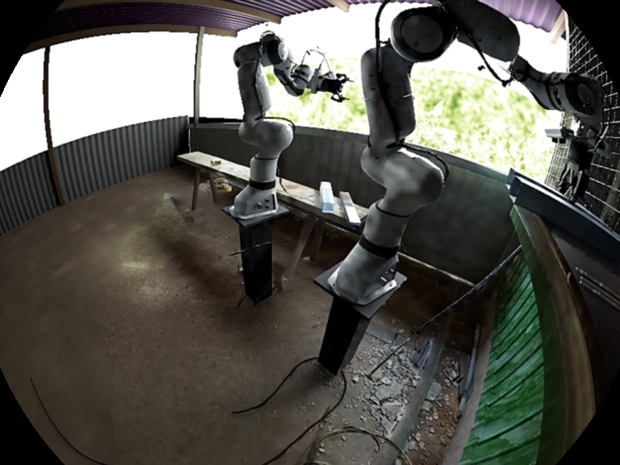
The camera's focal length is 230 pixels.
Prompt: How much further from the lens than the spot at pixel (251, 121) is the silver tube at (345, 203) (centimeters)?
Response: 32.2 centimetres.

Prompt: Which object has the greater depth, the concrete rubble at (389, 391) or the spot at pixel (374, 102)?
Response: The concrete rubble at (389, 391).

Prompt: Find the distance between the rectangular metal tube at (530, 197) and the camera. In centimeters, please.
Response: 31.5 centimetres.

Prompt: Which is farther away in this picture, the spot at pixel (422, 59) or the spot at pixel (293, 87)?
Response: The spot at pixel (293, 87).

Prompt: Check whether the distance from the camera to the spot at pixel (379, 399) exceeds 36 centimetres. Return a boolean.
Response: True

